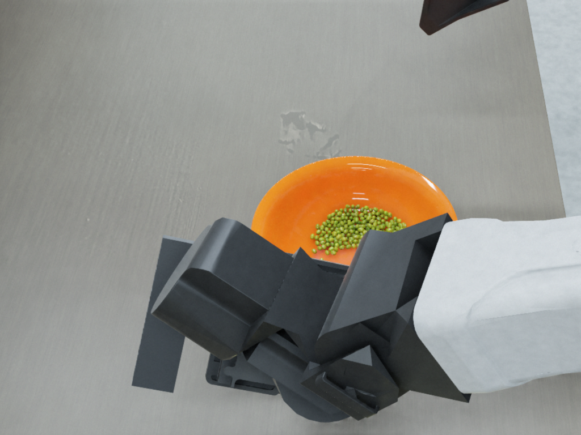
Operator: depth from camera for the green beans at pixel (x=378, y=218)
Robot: 760 mm
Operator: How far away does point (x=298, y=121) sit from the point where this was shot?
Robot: 884 mm
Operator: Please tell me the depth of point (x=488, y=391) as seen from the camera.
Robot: 365 mm
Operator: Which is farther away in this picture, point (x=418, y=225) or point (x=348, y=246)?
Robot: point (x=348, y=246)
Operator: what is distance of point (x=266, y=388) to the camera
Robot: 560 mm
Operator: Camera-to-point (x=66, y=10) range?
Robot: 1049 mm
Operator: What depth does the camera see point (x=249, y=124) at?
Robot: 885 mm
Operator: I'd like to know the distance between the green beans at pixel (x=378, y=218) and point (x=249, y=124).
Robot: 202 mm
